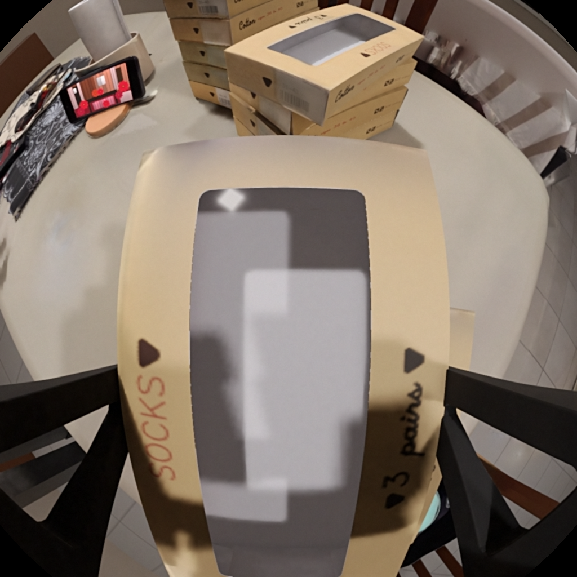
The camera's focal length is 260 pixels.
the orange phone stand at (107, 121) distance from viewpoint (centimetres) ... 27.4
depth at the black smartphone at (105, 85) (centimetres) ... 24.0
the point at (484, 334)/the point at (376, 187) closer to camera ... point at (376, 187)
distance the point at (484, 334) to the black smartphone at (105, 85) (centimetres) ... 63.8
